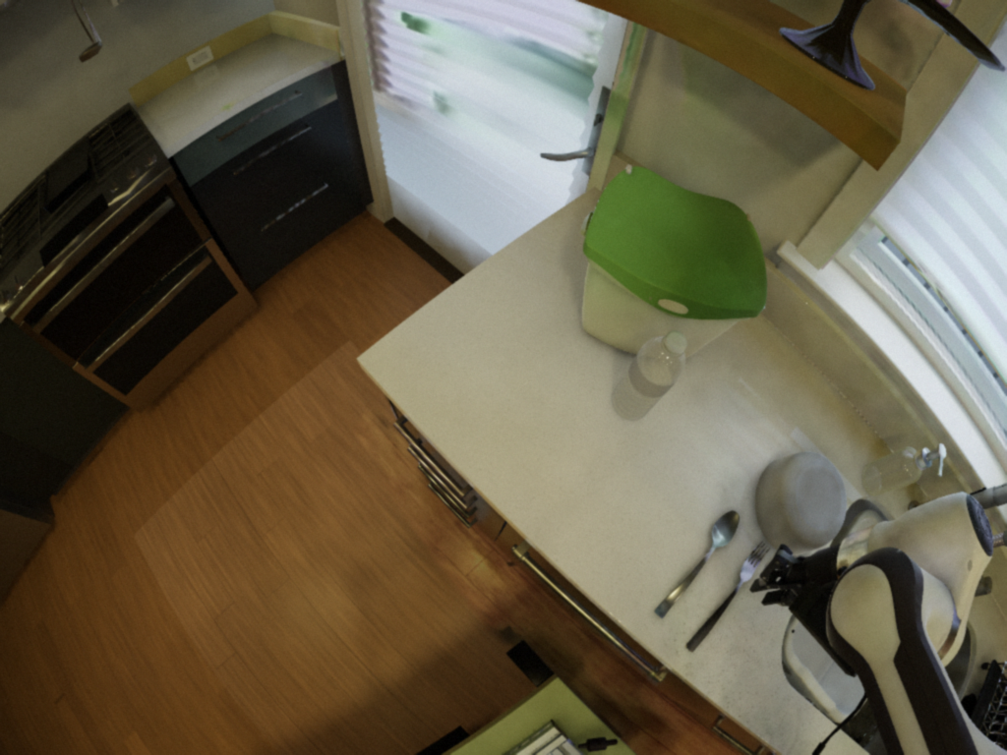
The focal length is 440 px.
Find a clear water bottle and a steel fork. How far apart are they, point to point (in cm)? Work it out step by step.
Clear water bottle: at (642, 380), depth ≈ 55.5 cm
Steel fork: at (746, 570), depth ≈ 56.5 cm
Offset across the image ≈ 35.5 cm
Depth offset = 56.5 − 55.5 = 1.0 cm
Straight-line distance = √(offset across the image² + depth offset²) = √(35.5² + 1.0²) = 35.5 cm
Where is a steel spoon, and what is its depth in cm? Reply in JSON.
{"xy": [723, 526], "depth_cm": 59.7}
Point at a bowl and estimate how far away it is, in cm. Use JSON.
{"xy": [806, 505], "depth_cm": 54.7}
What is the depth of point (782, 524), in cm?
55.0
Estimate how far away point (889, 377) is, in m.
0.610
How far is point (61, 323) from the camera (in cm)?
92.2
